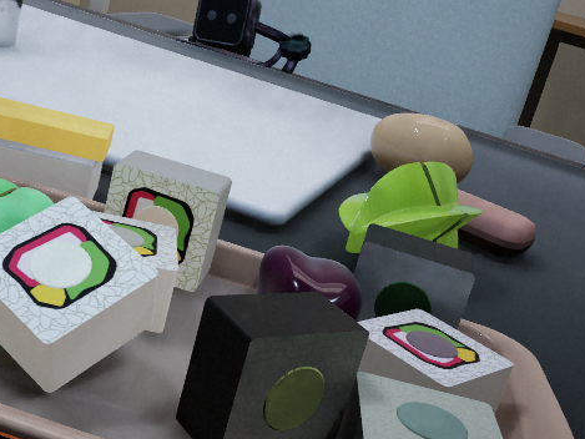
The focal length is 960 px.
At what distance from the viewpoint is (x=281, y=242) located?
40.5 centimetres

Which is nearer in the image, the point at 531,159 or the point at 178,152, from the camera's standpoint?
the point at 178,152

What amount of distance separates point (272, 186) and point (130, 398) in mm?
206

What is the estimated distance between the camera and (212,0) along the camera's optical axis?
79.3cm

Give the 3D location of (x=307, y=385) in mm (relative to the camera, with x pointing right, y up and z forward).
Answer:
(4, -41, 237)

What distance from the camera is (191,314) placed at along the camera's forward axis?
31.0 cm

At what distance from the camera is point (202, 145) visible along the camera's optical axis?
481 millimetres

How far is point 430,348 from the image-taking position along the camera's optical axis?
28.0 cm

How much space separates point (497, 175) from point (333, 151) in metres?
0.147

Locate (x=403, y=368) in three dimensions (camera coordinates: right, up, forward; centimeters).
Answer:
(3.1, -4.2, 26.9)

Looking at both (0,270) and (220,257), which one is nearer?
(0,270)

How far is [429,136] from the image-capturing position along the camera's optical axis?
52.2 cm

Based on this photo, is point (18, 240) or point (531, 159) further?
point (531, 159)

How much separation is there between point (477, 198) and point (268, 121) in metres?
0.143

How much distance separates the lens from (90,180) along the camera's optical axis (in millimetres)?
364

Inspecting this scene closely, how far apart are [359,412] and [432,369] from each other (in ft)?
0.131

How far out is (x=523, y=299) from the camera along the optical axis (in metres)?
0.418
